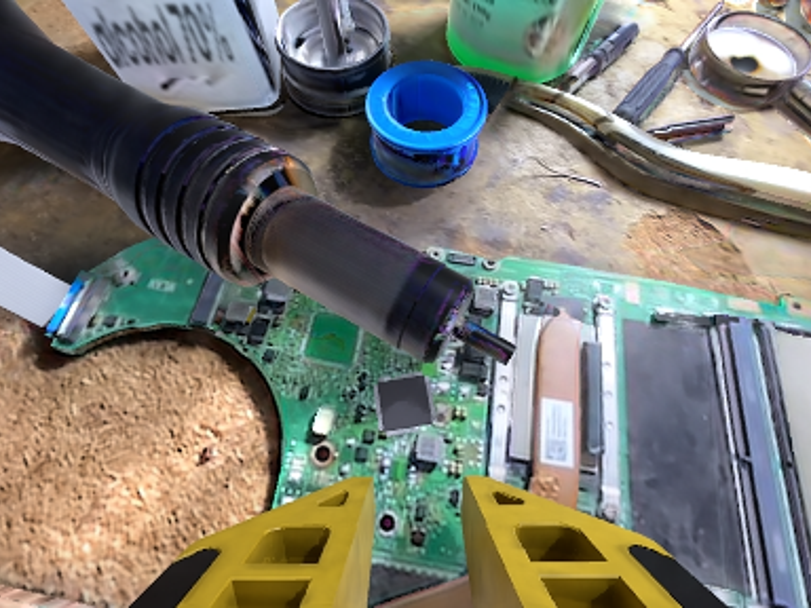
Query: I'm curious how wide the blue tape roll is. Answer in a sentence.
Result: It's about 3.6 centimeters across.
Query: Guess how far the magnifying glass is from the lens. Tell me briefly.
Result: 15.7 centimeters.
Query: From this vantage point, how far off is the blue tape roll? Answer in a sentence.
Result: I'd say 14.3 centimeters.
